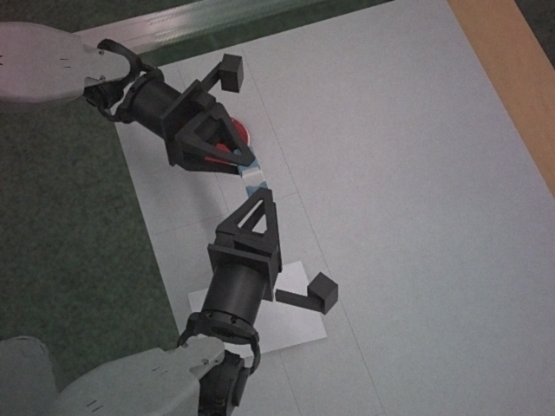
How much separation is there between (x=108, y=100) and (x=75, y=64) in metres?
0.06

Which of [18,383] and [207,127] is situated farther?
[18,383]

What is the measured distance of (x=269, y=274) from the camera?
1008 millimetres

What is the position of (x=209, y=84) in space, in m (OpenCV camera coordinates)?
(-0.081, -0.146, 1.153)

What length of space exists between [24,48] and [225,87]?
23.8 cm

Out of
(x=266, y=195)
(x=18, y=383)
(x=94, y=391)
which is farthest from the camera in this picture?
(x=18, y=383)

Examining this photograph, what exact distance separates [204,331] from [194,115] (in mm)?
264

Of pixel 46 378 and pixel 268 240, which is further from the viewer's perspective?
pixel 46 378

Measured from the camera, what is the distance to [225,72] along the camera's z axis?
1.14 metres

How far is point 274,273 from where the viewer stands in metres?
1.05

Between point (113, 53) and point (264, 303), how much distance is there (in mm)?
345

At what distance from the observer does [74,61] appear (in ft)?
3.61

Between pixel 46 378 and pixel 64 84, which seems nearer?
pixel 64 84

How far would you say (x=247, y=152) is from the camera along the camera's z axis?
109.4 cm

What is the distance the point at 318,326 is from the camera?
1.15m

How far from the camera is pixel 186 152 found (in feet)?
3.67

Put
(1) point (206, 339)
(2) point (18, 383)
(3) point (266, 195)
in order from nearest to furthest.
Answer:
(1) point (206, 339) → (3) point (266, 195) → (2) point (18, 383)

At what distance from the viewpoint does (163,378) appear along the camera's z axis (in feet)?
2.98

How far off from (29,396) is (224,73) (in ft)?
2.46

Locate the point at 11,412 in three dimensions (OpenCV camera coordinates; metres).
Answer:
(-0.436, 0.337, 1.598)

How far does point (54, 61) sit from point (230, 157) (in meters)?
0.22

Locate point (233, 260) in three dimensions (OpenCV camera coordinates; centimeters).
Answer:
(-4.5, 5.4, 100.2)

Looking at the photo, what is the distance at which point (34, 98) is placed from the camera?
42.40 inches
